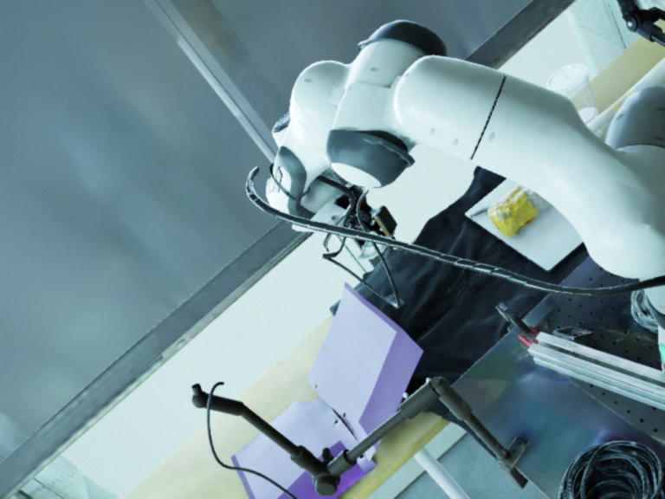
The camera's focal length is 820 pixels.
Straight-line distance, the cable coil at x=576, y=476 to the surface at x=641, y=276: 0.38 meters.
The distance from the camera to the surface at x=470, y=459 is 2.27 meters.
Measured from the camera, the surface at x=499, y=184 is 1.85 meters away.
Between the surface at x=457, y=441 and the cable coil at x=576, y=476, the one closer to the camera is the cable coil at x=576, y=476.
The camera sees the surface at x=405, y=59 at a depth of 1.01 meters.
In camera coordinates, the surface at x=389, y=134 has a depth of 0.98 meters.
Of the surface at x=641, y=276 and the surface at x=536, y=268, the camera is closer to the surface at x=641, y=276.
